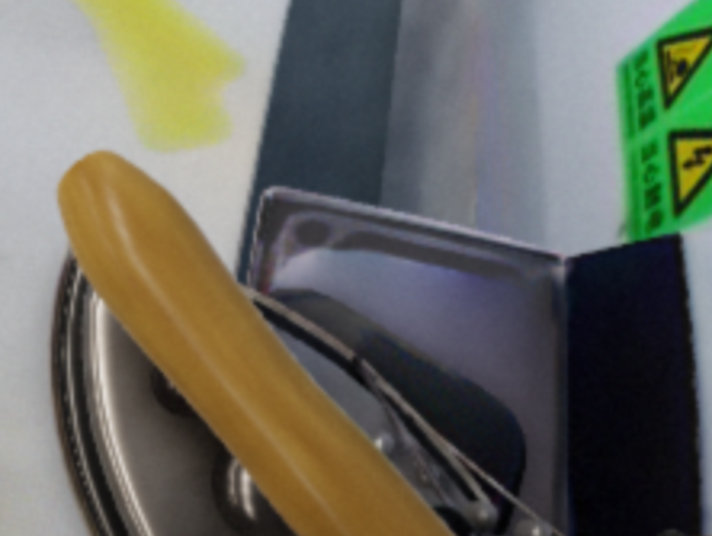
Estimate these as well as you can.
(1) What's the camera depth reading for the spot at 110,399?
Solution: 0.212 m
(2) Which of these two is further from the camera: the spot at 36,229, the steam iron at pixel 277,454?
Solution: the spot at 36,229
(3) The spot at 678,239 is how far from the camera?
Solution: 0.286 m
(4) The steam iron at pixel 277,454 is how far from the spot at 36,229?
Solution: 0.189 m
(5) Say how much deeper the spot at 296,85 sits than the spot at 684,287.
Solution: 1.019 m
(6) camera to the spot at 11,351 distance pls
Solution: 0.244 m
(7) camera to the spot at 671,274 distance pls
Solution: 0.282 m
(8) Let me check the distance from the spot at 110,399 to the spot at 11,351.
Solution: 0.071 m
